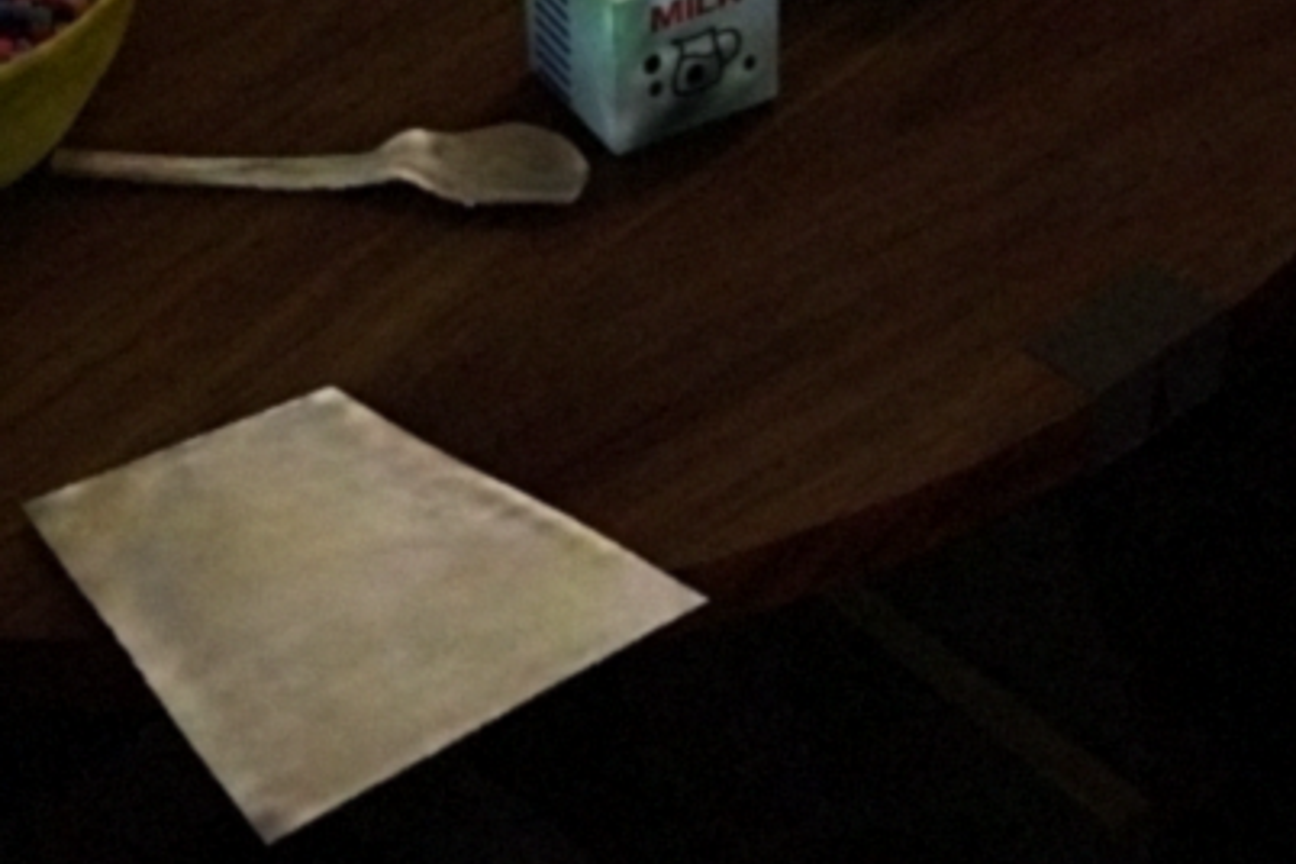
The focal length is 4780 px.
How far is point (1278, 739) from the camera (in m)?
2.631
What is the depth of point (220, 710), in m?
1.135
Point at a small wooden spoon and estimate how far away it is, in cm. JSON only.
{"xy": [491, 178], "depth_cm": 128.5}
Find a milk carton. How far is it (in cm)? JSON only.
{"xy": [681, 30], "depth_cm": 127.6}
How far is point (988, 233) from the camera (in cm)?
127.2
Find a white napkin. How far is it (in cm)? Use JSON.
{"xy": [307, 694], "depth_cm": 114.0}
